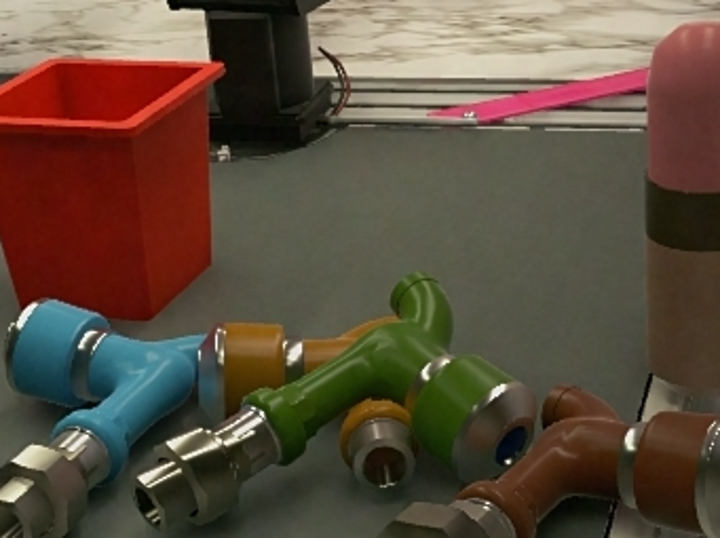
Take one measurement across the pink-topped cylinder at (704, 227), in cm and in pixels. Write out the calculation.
True span ≈ 13.7 cm
Endpoints: (704, 21), (704, 398)
Span in the image = 398 - 21 = 377 px
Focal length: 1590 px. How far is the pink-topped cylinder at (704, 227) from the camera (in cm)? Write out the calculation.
Distance = focal length * true span / span in the image = 1590 * 13.7 / 377 = 57.8 cm
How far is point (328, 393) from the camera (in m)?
0.545
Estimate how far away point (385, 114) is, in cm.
92.9
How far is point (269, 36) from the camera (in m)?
0.860
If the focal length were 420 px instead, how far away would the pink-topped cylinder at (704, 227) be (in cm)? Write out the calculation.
Distance = focal length * true span / span in the image = 420 * 13.7 / 377 = 15.3 cm
